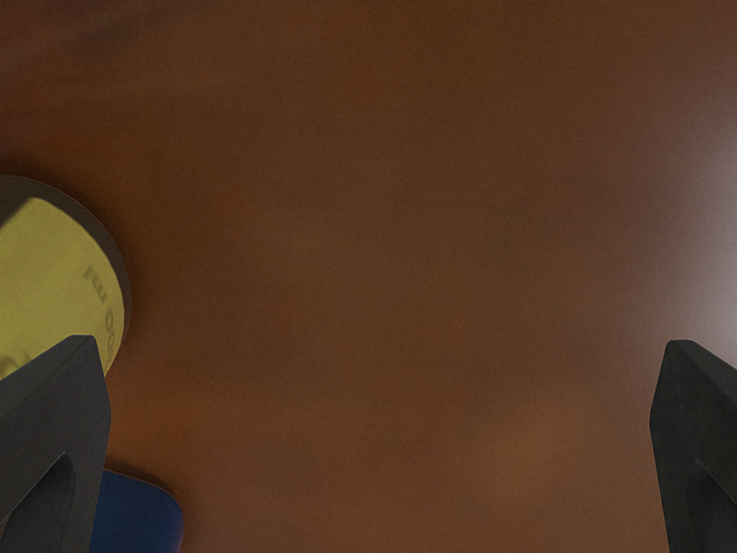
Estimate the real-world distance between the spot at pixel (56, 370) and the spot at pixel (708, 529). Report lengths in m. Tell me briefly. approx 0.073 m
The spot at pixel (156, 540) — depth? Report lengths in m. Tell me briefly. Close to 0.285 m.
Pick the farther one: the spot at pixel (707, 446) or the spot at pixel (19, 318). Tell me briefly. Probably the spot at pixel (19, 318).
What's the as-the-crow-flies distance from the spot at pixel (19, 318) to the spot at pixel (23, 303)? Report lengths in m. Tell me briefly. Around 0.005 m, point to point.
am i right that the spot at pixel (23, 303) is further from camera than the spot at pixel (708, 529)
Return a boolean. true
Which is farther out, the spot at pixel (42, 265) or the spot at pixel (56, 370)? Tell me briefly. the spot at pixel (42, 265)
